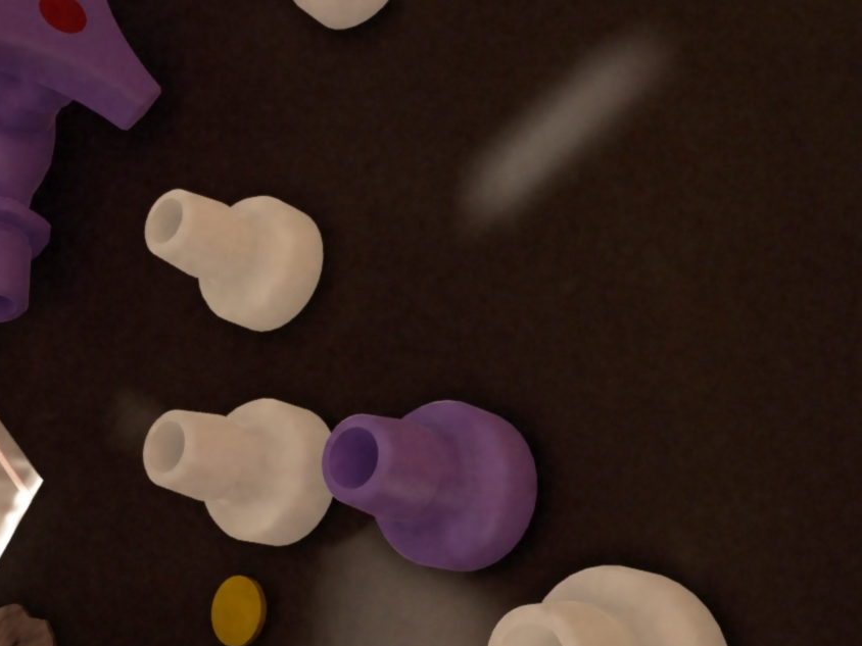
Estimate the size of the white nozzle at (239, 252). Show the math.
Physical span ≈ 3.3 cm
Endpoints: (151, 209), (314, 290)
Span in the image = √((314 - 151)² + (290 - 209)²) = 182 px
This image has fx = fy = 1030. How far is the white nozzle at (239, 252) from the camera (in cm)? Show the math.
Depth = focal length × physical span / span in the image = 1030 × 3.3 / 182 = 18.7 cm
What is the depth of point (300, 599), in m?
0.174
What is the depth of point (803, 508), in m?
0.127
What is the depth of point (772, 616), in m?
0.126
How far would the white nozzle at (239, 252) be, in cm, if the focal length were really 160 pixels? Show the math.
Depth = focal length × physical span / span in the image = 160 × 3.3 / 182 = 2.9 cm
